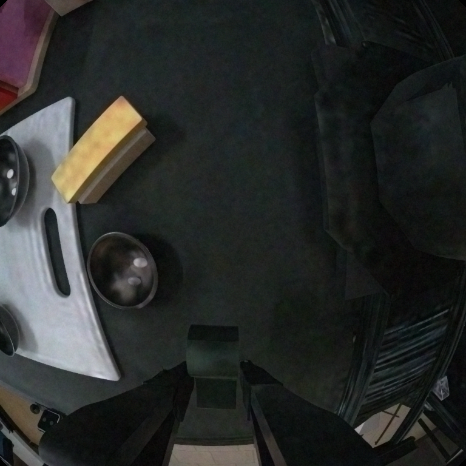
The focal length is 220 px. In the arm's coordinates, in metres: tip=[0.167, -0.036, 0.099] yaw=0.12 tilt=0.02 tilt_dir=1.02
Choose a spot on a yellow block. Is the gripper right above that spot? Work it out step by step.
Yellow block: at (118, 139)
Going straight down, the gripper lands at: (221, 305)
Offset right in the image ≈ -0.061 m
Offset up in the image ≈ 0.118 m
Image right, in the arm's axes = (cos(yaw), sin(yaw)) = (cos(0.12), sin(0.12)) = (0.993, 0.120)
Image up, in the arm's axes = (-sin(yaw), cos(yaw)) = (-0.120, 0.993)
Move = offset right × image right + offset up × image up = -0.061 × (0.993, 0.120) + 0.118 × (-0.120, 0.993) = (-0.075, 0.110) m
New position = tip + move = (0.167, -0.036) + (-0.075, 0.110) = (0.092, 0.074) m
Distance to move = √((-0.075)² + 0.110²) = 0.133 m
Lined up (within 0.02 m)? 0.133 ≥ 0.02, so no
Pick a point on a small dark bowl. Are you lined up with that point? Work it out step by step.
Small dark bowl: at (119, 268)
Going straight down, the gripper lands at: (221, 305)
Offset right in the image ≈ -0.080 m
Offset up in the image ≈ 0.028 m
Image right, in the arm's axes = (cos(yaw), sin(yaw)) = (cos(0.12), sin(0.12)) = (0.993, 0.120)
Image up, in the arm's axes = (-sin(yaw), cos(yaw)) = (-0.120, 0.993)
Move = offset right × image right + offset up × image up = -0.080 × (0.993, 0.120) + 0.028 × (-0.120, 0.993) = (-0.083, 0.018) m
New position = tip + move = (0.167, -0.036) + (-0.083, 0.018) = (0.084, -0.018) m
Distance to move = √((-0.083)² + 0.018²) = 0.085 m
Lined up (within 0.02 m)? 0.085 ≥ 0.02, so no
